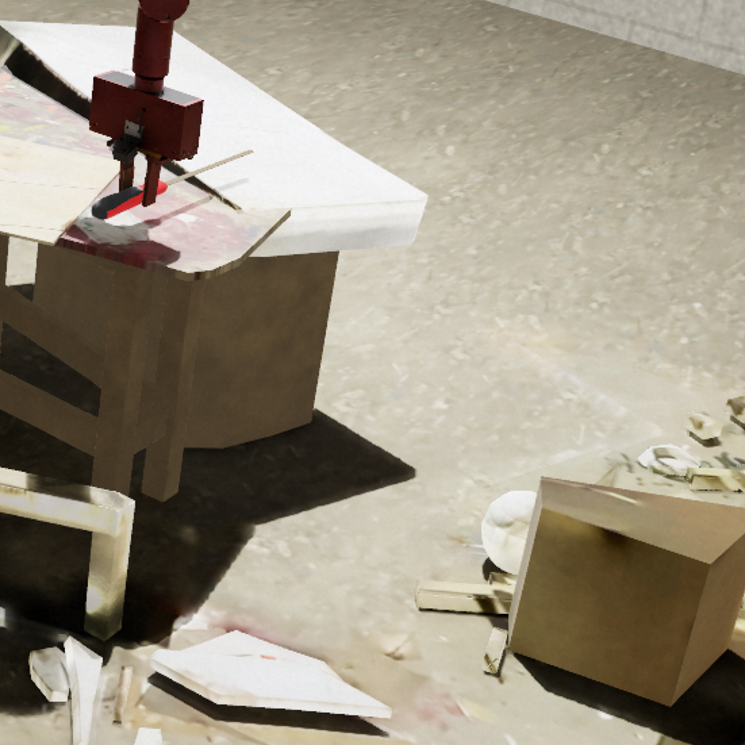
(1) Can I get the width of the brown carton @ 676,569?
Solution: 31cm
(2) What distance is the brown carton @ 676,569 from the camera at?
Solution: 216cm
